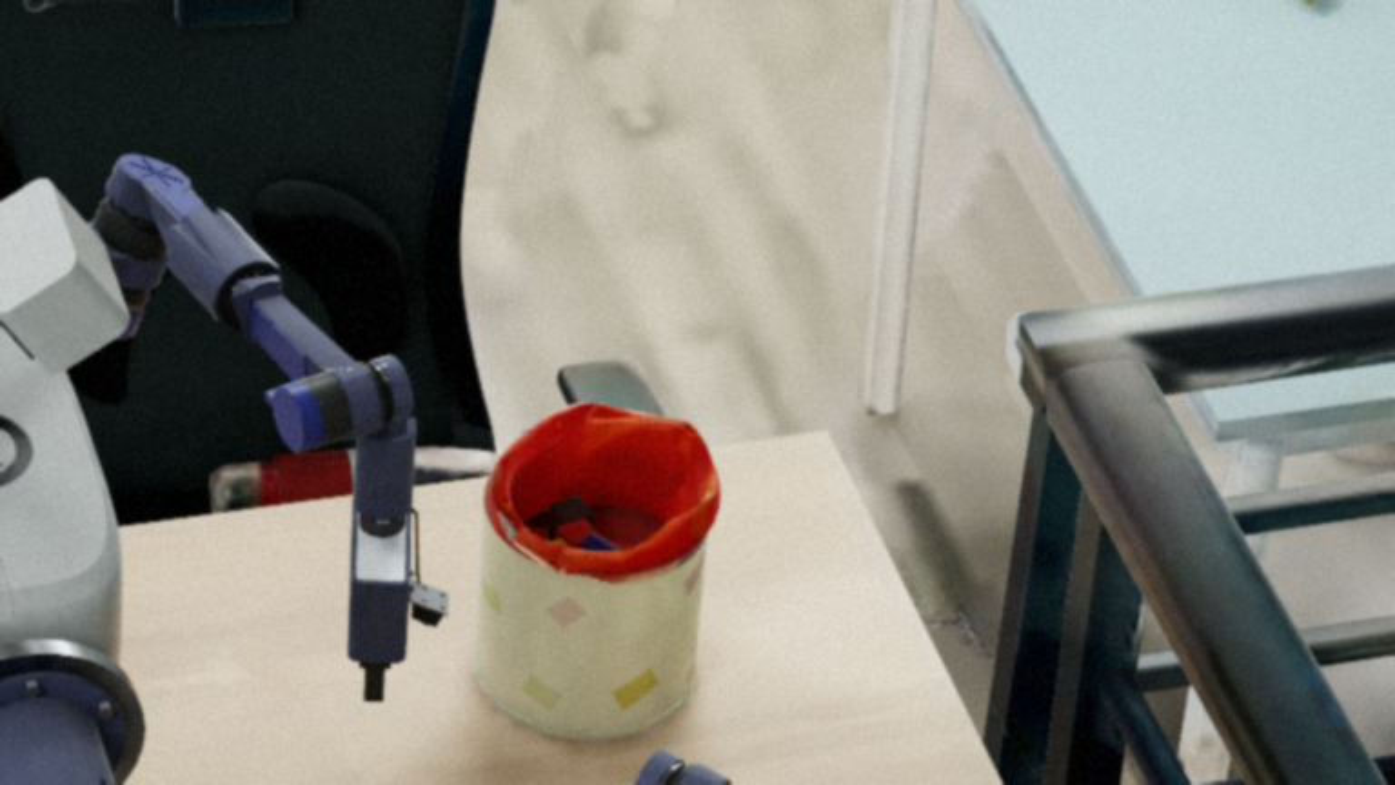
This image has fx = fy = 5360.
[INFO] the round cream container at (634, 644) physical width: 0.6 ft
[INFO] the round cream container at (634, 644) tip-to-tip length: 0.9 ft
